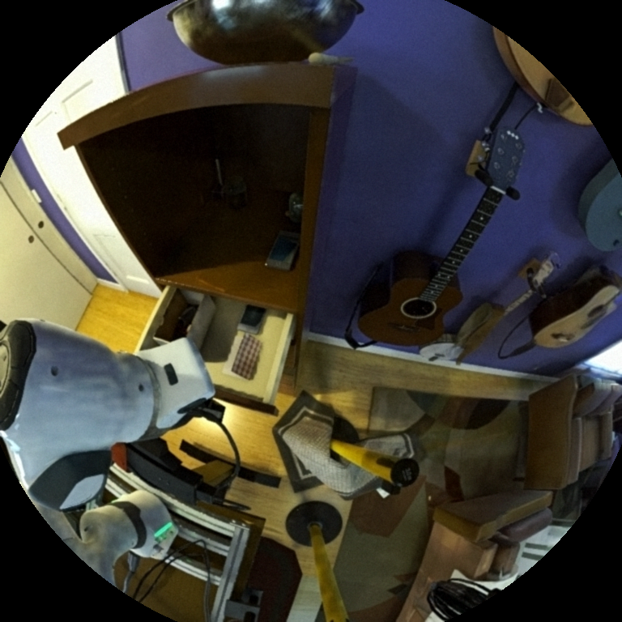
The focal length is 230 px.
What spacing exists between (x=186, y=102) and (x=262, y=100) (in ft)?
0.23

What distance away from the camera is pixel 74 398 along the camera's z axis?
0.252ft

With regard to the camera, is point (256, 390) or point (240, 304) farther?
point (240, 304)

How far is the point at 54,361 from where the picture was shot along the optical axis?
0.07m

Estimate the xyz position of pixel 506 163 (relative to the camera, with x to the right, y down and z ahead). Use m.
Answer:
(0.400, -0.302, 0.287)

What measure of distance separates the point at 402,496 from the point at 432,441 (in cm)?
43.1

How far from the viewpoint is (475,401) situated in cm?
142.2

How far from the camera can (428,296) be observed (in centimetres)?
68.5

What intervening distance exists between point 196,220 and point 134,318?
1546 millimetres

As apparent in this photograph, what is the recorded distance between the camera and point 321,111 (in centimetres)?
13.6

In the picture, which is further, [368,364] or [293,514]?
[368,364]

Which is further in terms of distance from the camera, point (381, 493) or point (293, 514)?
point (381, 493)

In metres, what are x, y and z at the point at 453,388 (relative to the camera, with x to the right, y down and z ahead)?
(1.074, 0.585, 1.470)

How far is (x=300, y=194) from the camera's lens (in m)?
0.50

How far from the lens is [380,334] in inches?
38.69

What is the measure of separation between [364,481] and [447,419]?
76.4cm

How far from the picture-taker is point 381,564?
0.83 meters
